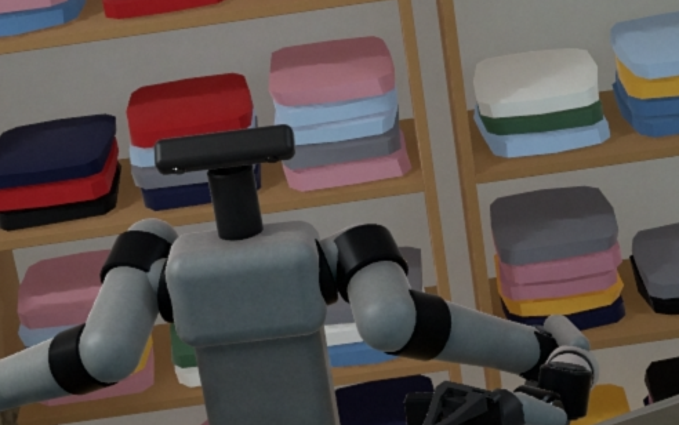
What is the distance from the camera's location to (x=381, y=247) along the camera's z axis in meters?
2.63

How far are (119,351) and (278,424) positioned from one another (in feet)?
0.86

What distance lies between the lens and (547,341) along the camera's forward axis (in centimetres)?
269.4

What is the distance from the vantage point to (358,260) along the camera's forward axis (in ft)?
8.60

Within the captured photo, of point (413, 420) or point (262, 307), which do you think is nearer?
point (413, 420)

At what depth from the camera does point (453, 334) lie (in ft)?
8.60

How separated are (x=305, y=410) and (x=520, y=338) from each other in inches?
11.88

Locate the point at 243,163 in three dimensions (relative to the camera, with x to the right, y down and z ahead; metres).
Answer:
(-0.122, -0.062, 2.602)

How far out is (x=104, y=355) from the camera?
2586mm

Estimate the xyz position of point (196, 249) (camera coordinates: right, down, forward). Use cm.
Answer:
(-18.4, 4.7, 263.5)

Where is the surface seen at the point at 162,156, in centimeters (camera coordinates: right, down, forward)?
(-22.5, -7.1, 260.0)

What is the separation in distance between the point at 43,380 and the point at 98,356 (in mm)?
113

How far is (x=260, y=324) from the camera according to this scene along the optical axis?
263.7cm

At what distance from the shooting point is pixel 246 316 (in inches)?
103.66

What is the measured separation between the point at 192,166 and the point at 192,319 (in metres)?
0.20

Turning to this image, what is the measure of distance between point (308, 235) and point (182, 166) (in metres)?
0.19

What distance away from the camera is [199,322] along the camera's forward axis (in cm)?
263.8

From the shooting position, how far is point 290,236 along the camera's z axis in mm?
2629

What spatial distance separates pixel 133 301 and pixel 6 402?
23.8 cm
